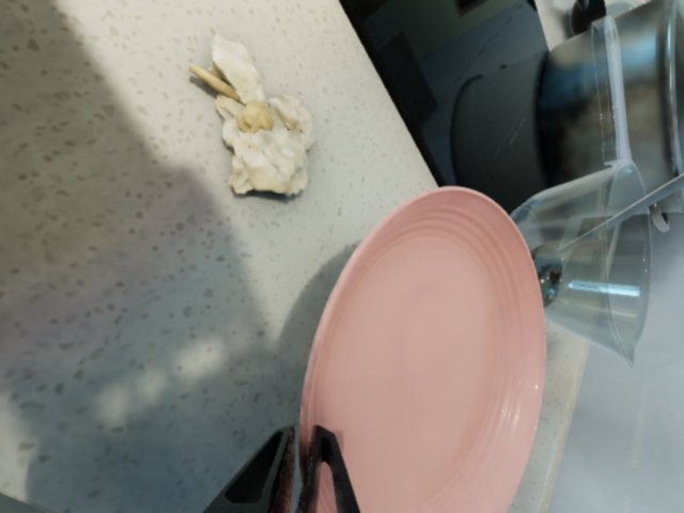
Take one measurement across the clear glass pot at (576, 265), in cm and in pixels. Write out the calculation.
Physical size ~ 12.2 cm
Edges: (514, 210), (644, 188)
Size in pixels = sqrt((644 - 514)**2 + (210 - 188)**2) = 132 px
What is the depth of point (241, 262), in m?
0.170
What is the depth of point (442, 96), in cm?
27.0
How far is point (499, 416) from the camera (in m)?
0.228
